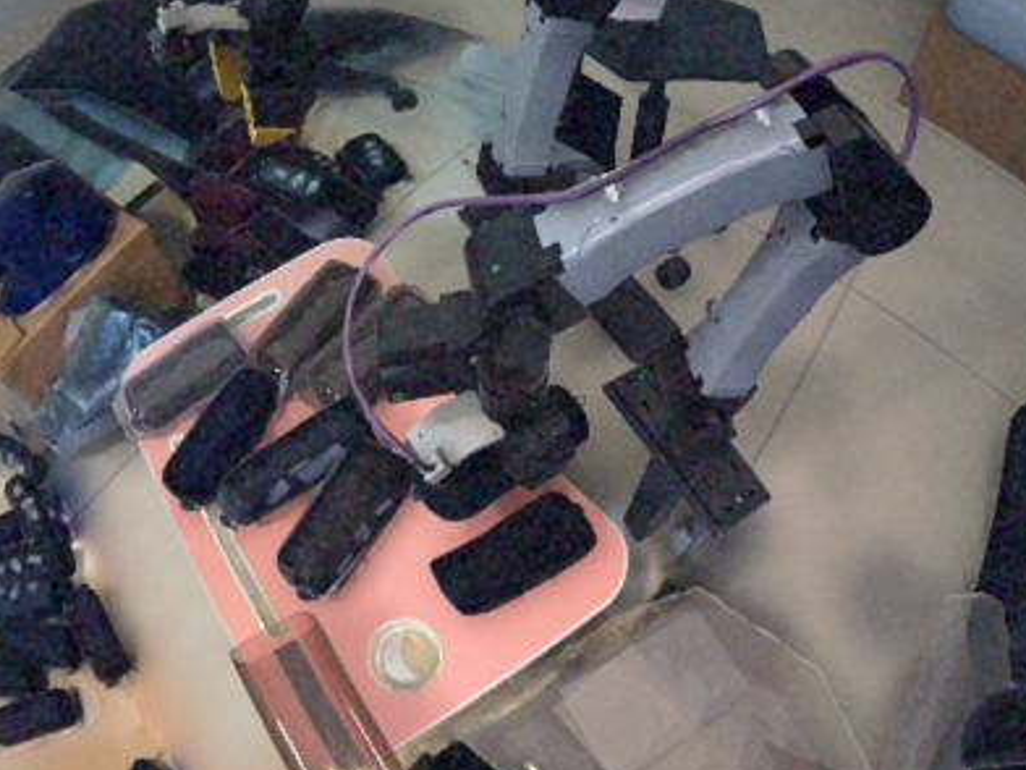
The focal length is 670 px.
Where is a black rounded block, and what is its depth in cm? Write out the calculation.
Position in the image: (503, 567)
Edges: (445, 598), (583, 513)
Size in pixels = sqrt((583 - 445)^2 + (598 - 513)^2) = 162 px
Actual size: about 15.3 cm
Distance = focal length * actual size / size in pixels = 670 * 15.3 / 162 = 63.3 cm
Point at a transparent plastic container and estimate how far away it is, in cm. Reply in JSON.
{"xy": [307, 687], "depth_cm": 54.7}
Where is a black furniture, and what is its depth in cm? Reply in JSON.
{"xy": [726, 45], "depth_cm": 73.2}
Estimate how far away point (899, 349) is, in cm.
104.7
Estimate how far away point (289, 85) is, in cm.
46.3
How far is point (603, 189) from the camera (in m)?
0.370
